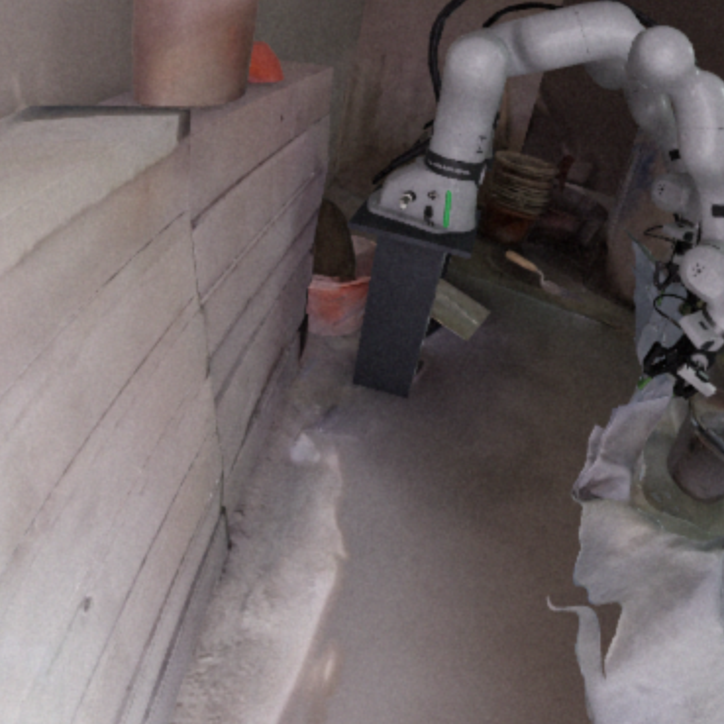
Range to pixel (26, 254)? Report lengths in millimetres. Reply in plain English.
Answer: It's roughly 289 mm from the lens.
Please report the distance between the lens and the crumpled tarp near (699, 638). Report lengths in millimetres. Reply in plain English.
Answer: It's about 569 mm away.
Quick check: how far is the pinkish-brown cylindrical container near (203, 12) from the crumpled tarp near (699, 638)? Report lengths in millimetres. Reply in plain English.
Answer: Best guess: 988 mm.
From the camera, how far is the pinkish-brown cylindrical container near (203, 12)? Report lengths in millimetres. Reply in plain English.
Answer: 492 mm from the camera.
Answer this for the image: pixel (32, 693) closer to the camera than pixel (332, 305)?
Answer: yes
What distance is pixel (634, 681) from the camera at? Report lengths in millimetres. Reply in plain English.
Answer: It's roughly 573 mm from the lens.
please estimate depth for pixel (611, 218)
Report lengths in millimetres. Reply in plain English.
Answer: 1835 mm or so.
